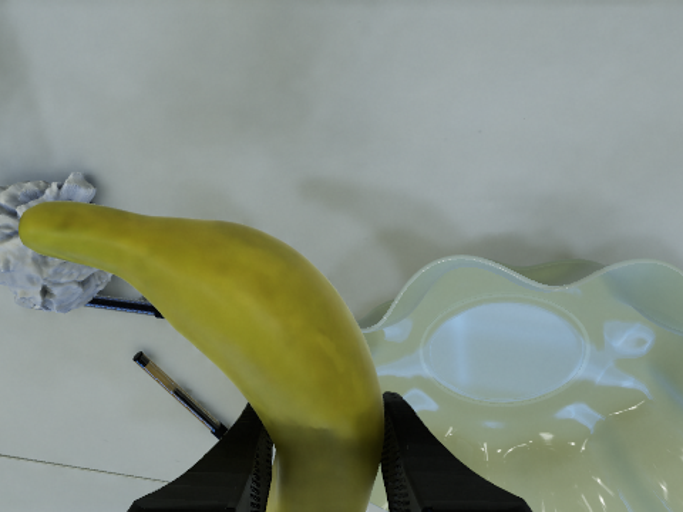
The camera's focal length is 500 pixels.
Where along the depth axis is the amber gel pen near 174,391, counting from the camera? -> 34.2 centimeters.
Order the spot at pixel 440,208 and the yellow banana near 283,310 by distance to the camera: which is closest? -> The yellow banana near 283,310.
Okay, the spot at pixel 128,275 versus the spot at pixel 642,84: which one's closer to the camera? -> The spot at pixel 128,275.
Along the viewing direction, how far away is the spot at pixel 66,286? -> 25.5 centimeters.
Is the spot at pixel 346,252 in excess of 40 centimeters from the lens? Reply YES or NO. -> NO.
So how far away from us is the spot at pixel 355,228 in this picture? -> 25.2 centimeters.
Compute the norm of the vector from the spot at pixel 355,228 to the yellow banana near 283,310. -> 14.3 centimeters.
